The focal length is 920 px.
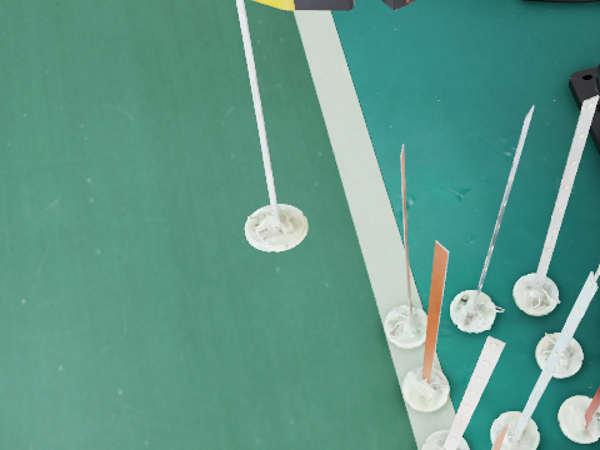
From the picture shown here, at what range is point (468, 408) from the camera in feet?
2.02

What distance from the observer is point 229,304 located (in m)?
0.84

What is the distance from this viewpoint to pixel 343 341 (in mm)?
817

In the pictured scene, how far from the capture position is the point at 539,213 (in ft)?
2.80

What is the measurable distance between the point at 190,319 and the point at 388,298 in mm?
180

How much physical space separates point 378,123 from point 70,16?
0.37 m

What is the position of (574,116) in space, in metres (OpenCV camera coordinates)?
(0.272, -0.107, 0.899)

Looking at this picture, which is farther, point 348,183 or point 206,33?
point 206,33

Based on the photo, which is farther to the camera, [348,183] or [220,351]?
[348,183]

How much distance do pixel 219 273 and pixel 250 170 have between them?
113 millimetres

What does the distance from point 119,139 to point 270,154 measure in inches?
6.12

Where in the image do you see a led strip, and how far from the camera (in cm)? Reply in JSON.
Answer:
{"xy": [275, 231], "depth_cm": 57.9}

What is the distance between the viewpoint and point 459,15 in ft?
3.18

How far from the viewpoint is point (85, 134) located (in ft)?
3.09

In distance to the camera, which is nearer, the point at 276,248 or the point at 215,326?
the point at 276,248

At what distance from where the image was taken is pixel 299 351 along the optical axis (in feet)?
2.68

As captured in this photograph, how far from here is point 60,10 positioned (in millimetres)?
1022

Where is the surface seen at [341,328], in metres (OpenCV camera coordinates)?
(0.038, 0.093, 0.823)
